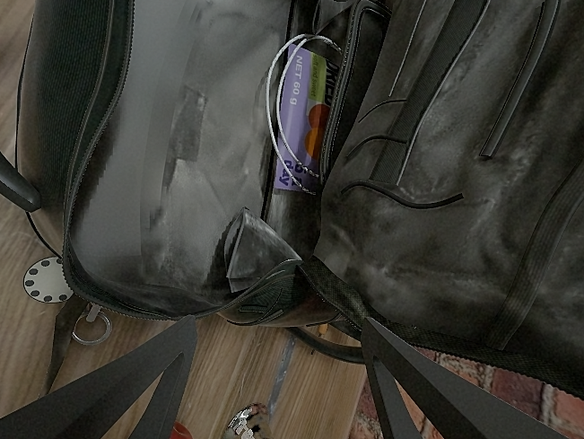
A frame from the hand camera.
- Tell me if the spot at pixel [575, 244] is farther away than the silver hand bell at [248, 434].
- no
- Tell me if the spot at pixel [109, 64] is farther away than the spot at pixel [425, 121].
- no
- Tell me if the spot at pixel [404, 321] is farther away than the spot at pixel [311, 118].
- no
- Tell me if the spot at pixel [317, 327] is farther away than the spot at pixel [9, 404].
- yes
